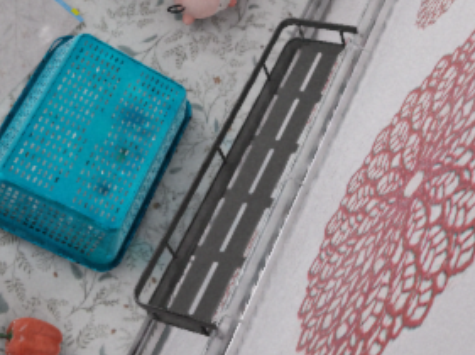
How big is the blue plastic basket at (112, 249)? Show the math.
True size ≈ 33.0 cm
Edge pixels: (32, 243), (126, 55)
Size in pixels = √((126 − 32)² + (243 − 55)²) = 210 px
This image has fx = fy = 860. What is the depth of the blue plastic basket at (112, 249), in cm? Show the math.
Depth = focal length × true size ÷ size in pixels = 860 × 33.0 ÷ 210 = 135.1 cm
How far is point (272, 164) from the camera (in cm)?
114.8
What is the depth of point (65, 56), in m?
1.35
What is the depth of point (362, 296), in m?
0.74
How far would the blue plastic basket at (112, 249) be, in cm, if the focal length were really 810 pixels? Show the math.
Depth = focal length × true size ÷ size in pixels = 810 × 33.0 ÷ 210 = 127.3 cm
